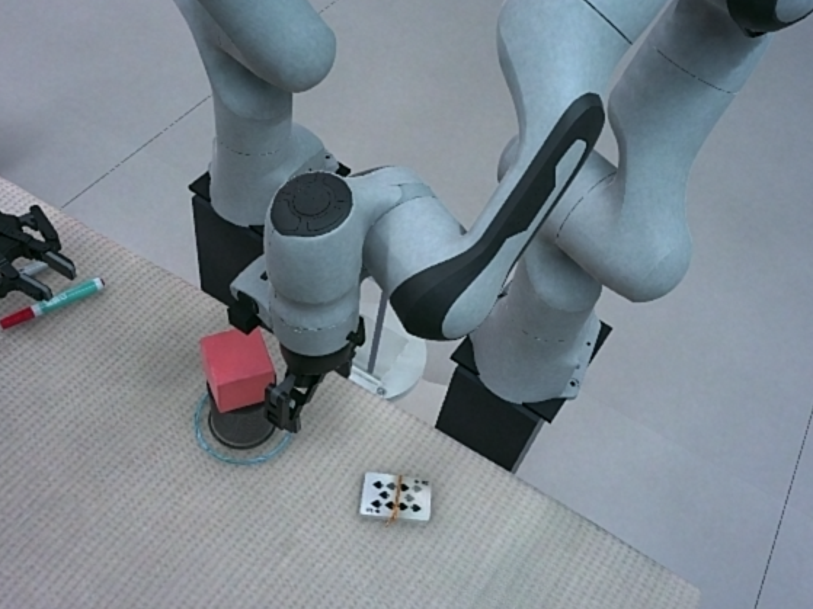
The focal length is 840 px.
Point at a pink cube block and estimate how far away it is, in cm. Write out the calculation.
Position in the image: (250, 368)
Opposite edges: (227, 330), (249, 405)
Size in the image = sqrt((249 - 227)**2 + (405 - 330)**2) = 78 px
True size ~ 9.4 cm
Distance from the camera = focal length * true size / size in the image = 840 * 9.4 / 78 = 101.2 cm
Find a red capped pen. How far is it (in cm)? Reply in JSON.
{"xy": [69, 298], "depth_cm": 115.8}
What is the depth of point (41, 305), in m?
1.141
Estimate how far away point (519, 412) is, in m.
1.178
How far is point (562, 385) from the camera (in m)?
1.169
